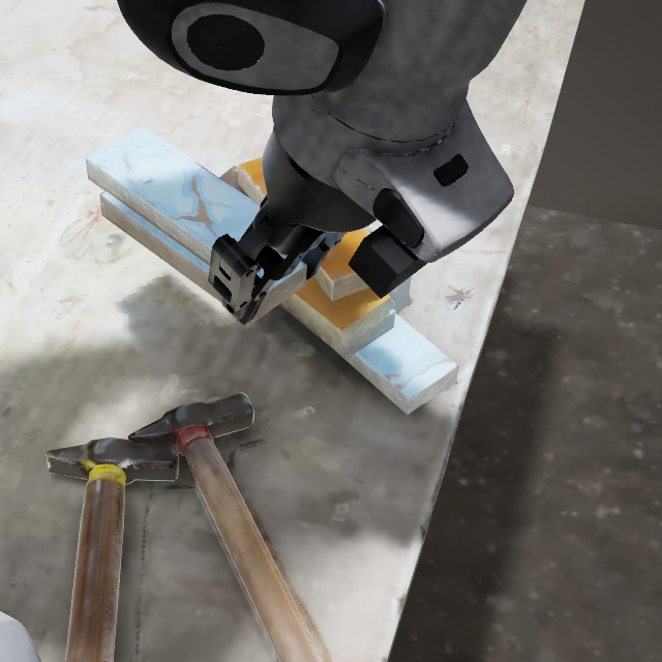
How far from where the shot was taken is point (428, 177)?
0.58 metres

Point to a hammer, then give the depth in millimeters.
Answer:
[273,613], 733 millimeters

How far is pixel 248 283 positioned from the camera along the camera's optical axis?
0.67m

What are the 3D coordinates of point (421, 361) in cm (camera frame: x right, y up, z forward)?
(6.7, -2.3, 89.0)

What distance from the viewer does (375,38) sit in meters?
0.51

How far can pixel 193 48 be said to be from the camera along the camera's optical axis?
49.9 cm

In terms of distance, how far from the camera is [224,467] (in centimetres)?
80.8

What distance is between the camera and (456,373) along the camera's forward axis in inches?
35.20

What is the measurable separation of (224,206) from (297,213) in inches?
5.87

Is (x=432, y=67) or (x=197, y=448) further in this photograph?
(x=197, y=448)

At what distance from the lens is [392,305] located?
94.0 cm

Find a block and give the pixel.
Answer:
[147,230]

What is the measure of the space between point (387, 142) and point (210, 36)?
11.1cm

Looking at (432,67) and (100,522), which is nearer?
(432,67)

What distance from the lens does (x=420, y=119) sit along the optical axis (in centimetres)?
55.9

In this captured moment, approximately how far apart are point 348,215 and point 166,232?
0.19 m

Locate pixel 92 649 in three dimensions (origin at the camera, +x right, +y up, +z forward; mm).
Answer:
(-141, -188, 708)

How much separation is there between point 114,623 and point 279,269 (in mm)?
241

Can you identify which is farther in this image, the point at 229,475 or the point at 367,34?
the point at 229,475
